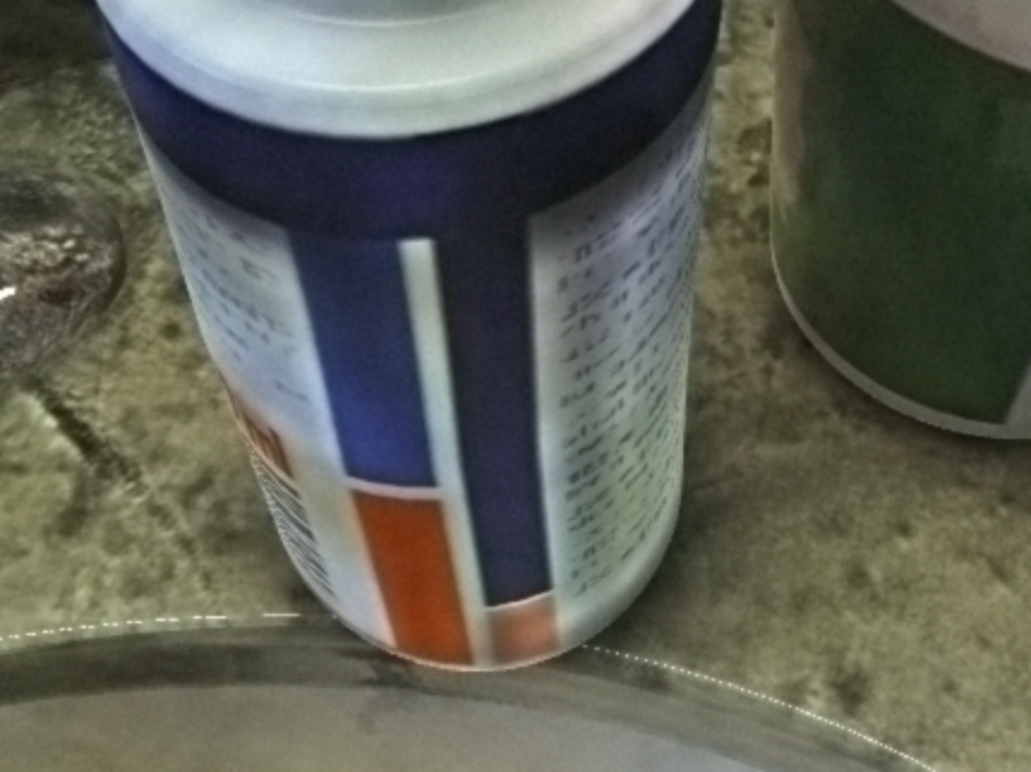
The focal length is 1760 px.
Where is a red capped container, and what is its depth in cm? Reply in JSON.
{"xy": [432, 310], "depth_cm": 17.9}
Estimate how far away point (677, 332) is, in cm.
21.9
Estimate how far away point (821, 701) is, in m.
0.26
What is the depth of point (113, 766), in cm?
31.0
